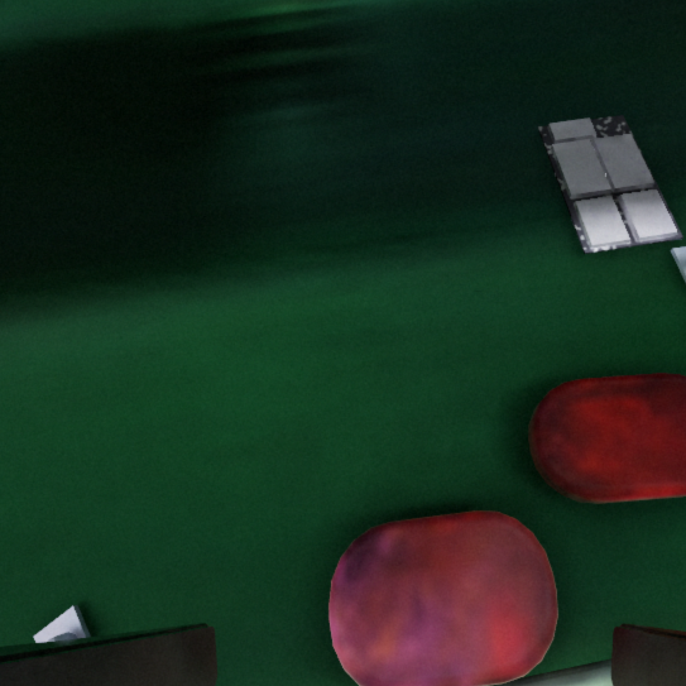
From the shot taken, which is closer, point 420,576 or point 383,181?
point 420,576

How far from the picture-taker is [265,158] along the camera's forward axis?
219 mm

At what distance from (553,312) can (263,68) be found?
0.18m

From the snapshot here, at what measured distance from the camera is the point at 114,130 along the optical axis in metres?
0.24

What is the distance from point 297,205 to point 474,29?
0.426ft

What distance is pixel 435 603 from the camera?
14.6 cm

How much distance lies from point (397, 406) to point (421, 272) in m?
0.05

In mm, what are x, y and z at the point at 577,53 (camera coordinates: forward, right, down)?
(215, 111, -138)

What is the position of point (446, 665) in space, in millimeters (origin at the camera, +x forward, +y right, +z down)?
(142, 27, 74)

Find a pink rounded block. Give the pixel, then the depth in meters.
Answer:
[479,612], 0.144 meters

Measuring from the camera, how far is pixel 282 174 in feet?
0.70

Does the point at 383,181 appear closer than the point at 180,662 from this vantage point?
No

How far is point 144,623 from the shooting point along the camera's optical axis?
0.17m

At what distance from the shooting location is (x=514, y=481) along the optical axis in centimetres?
16.4

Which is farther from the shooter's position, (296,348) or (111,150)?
(111,150)

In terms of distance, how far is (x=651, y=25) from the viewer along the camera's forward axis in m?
0.21

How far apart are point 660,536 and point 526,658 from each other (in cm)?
5.1

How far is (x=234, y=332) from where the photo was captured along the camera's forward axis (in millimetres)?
195
